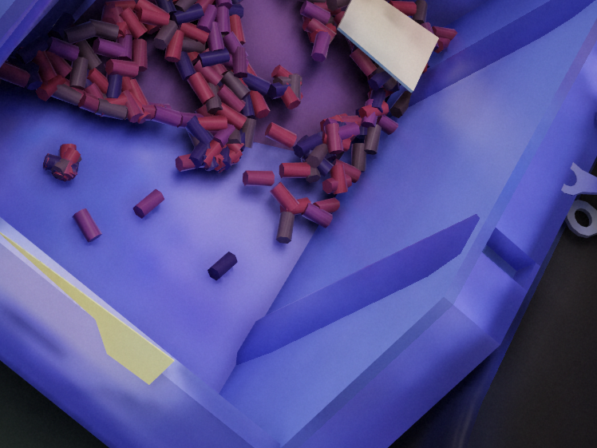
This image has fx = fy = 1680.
What distance is the spot at pixel (110,405) from the camera at? Report lengths in inches. Answer: 12.9
Work out how far the spot at pixel (167,41) is from the camera's viewpoint. Report lengths in inches. Answer: 15.6
Give the depth of the fork terminal @ (581,187) relative to the camera. Report lengths in inches. Answer: 13.6
Check which of the spot at pixel (465,328) and the red offcut @ (365,66) is farther from the camera. Answer: red offcut @ (365,66)
